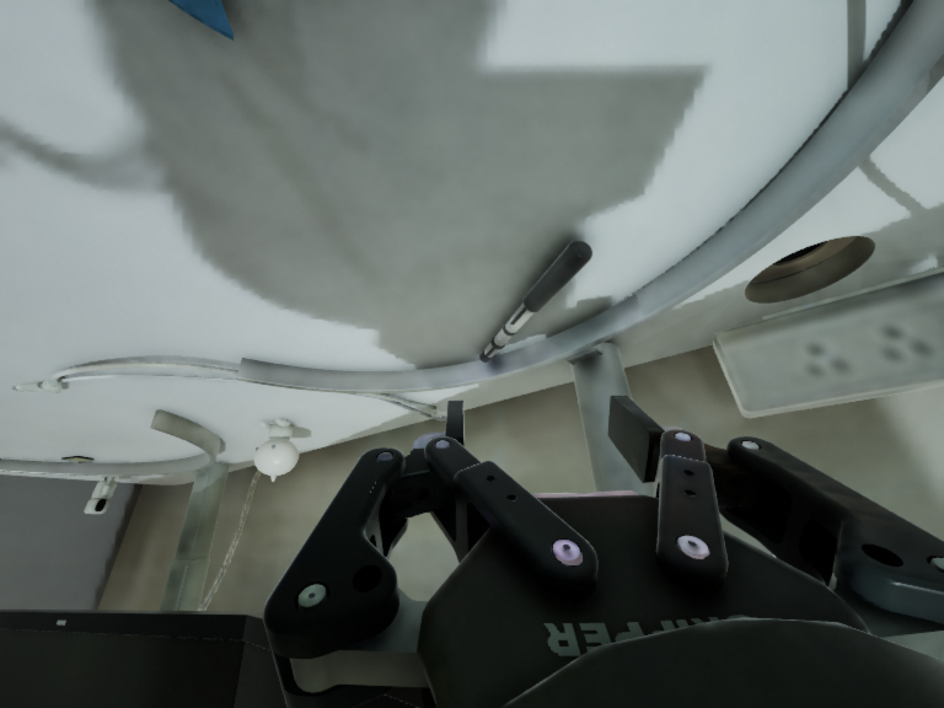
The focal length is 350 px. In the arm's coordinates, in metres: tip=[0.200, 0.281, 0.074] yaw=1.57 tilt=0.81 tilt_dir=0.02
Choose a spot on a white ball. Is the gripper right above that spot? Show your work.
White ball: at (273, 452)
Where the gripper would land: (514, 273)
Gap right in the image ≈ -0.260 m
Gap up in the image ≈ -0.246 m
Image right, in the arm's axes = (cos(yaw), sin(yaw)) = (cos(1.57), sin(1.57)) = (0.001, 1.000)
Image up, in the arm's axes = (-sin(yaw), cos(yaw)) = (-1.000, 0.001)
Move = gap right · image right + gap up · image up = -0.260 · (0.001, 1.000) + (-0.246) · (-1.000, 0.001) = (0.246, -0.260) m
New position = tip + move = (0.200, 0.281) + (0.246, -0.260) = (0.446, 0.021) m
Distance to move = √(0.246² + (-0.260)²) = 0.358 m
Lined up (within 0.02 m)? 0.358 ≥ 0.02, so no
